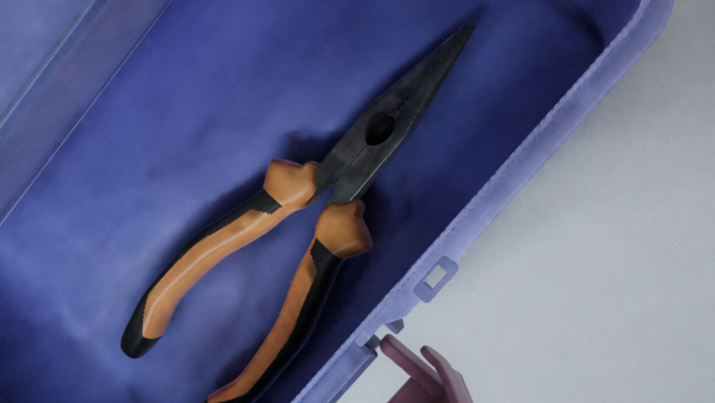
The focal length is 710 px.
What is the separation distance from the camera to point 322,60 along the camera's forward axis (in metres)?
0.250

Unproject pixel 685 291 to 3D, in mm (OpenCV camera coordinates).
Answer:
(103, 28, 221)

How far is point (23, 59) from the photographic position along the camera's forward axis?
19.4cm

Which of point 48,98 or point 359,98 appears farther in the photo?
point 359,98

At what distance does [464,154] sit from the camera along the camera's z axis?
9.35 inches

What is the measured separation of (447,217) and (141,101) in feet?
0.404

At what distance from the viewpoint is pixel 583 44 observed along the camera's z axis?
228 millimetres

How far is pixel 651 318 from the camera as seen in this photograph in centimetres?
22.4

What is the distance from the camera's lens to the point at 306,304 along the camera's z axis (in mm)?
233

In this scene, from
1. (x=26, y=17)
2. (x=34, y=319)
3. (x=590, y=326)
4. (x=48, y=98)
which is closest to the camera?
(x=48, y=98)

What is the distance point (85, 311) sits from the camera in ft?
0.897

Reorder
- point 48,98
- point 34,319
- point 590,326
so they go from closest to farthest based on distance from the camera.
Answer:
point 48,98, point 590,326, point 34,319

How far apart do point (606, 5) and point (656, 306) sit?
0.310ft

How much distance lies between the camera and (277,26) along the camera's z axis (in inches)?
10.03

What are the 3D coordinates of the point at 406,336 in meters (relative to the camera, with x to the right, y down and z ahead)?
(0.017, 0.046, 0.244)

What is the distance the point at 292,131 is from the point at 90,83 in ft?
0.279

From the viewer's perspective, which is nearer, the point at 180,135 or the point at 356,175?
the point at 356,175

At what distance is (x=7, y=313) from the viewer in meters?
0.282

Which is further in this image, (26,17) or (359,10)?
(359,10)

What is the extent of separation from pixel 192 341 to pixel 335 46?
0.390 feet

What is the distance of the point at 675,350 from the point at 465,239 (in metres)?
0.100

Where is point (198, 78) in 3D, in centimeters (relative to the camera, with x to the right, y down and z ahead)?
(-5.9, -4.5, 26.2)

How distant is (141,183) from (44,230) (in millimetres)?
46
